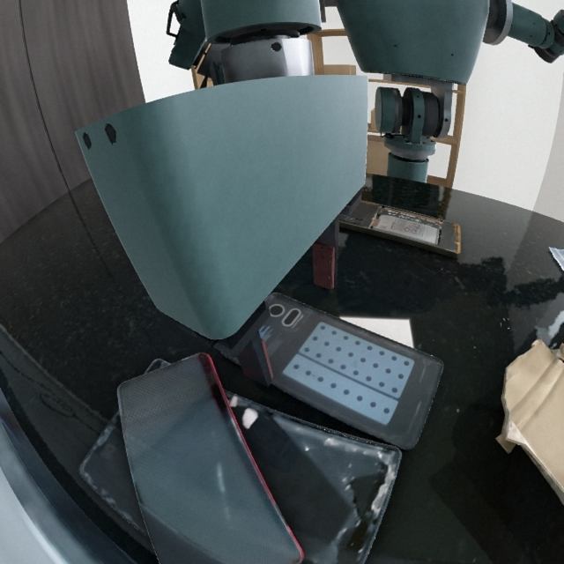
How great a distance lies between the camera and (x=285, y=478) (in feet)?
0.43

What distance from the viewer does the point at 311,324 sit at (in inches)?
8.78

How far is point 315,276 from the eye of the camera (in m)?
0.22

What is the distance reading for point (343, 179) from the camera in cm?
13.7

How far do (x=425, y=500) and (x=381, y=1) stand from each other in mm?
657

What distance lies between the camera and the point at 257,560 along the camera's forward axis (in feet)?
0.29

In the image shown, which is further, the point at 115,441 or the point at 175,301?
the point at 115,441

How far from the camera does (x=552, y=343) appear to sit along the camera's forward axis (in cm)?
17.0

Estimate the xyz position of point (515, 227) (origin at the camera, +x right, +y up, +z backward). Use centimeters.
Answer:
(34.5, 8.0, -30.7)

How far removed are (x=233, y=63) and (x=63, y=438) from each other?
0.27 metres

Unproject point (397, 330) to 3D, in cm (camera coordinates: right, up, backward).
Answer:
(9.3, -3.9, -21.0)

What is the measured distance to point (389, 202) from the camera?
1.217ft

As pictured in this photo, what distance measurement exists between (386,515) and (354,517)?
22 mm

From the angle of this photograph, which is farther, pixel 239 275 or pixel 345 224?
pixel 345 224

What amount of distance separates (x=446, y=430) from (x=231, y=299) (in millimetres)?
166

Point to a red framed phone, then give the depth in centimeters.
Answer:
[196,520], 10.7 centimeters

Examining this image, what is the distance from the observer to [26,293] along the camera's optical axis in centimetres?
30.0

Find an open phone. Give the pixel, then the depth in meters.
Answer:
(451, 240), 0.281 meters

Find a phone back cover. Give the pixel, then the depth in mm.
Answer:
(293, 334), 218 mm

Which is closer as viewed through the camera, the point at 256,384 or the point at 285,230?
the point at 285,230
